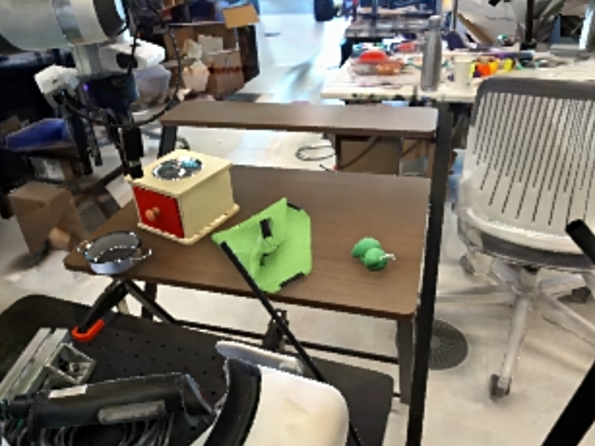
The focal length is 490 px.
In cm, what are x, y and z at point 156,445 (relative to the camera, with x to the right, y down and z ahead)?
(-15.6, 24.1, 54.0)

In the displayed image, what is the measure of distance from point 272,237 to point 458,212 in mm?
709

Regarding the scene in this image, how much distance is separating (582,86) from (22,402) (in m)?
1.09

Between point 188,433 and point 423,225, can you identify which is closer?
point 188,433

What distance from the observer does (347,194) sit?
1038mm

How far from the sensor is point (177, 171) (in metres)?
0.92

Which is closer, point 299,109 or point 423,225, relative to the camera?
point 423,225

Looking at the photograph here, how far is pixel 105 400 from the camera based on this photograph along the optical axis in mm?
522

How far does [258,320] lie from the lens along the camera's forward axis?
5.732 ft

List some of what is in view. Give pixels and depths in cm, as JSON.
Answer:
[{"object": "silver pot", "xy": [126, 243], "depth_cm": 91.1}, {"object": "wooden box", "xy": [163, 212], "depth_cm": 90.4}, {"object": "light chair", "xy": [508, 181], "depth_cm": 125.1}]

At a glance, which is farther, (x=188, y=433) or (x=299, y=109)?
(x=299, y=109)

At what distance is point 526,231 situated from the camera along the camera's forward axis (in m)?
1.25

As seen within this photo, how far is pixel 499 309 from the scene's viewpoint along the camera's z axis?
5.666 ft

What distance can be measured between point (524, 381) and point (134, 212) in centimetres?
120.4

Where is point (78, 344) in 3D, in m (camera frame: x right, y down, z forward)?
(-0.304, 0.166, 0.676)

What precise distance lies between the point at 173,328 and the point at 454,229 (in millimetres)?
1678

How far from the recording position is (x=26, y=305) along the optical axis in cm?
77.1

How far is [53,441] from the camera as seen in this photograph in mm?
549
